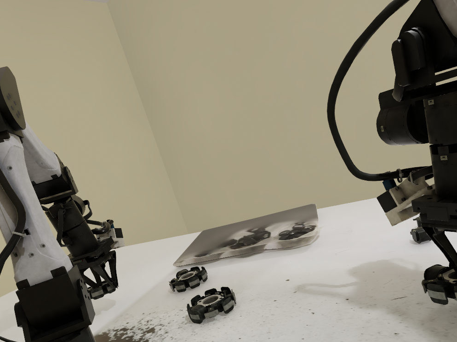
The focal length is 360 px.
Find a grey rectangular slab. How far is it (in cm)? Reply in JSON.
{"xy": [254, 240], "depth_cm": 88.9}
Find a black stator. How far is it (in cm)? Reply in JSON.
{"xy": [215, 303], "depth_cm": 60.1}
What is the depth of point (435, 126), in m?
0.368
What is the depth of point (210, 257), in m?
0.894
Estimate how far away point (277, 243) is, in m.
0.816
